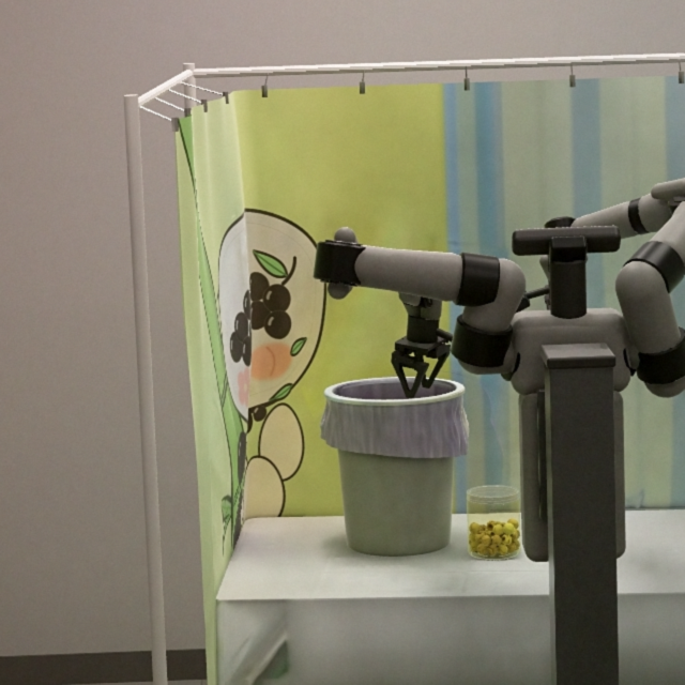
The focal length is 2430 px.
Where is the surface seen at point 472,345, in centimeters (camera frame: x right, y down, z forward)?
(21.3, 0.4, 398.7)

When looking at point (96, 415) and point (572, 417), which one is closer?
point (572, 417)

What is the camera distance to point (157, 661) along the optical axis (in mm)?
4088

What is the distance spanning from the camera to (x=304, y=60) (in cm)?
604.3

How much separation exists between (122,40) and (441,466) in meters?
1.91

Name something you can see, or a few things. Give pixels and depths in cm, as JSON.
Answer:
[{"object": "clear plastic popcorn jar", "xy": [501, 529], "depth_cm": 449.7}, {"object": "grey trash bin", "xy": [404, 521], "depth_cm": 454.2}, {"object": "white ring", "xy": [330, 392], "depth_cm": 459.0}, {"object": "clear plastic container", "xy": [481, 497], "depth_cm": 449.2}]

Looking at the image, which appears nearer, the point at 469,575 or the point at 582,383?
the point at 582,383

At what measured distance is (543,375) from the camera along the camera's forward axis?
4.01 m

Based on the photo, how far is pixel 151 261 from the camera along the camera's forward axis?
6123 millimetres

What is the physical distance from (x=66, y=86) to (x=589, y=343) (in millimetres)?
2402

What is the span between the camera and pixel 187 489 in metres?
6.22

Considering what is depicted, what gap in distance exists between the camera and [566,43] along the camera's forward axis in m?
6.04

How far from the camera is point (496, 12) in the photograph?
6029mm

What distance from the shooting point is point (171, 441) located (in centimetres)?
620.1

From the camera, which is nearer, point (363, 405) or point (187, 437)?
point (363, 405)

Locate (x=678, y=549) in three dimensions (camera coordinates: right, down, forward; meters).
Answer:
(0.626, 0.386, 4.538)

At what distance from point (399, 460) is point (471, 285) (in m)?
0.66

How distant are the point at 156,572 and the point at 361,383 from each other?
0.79 m
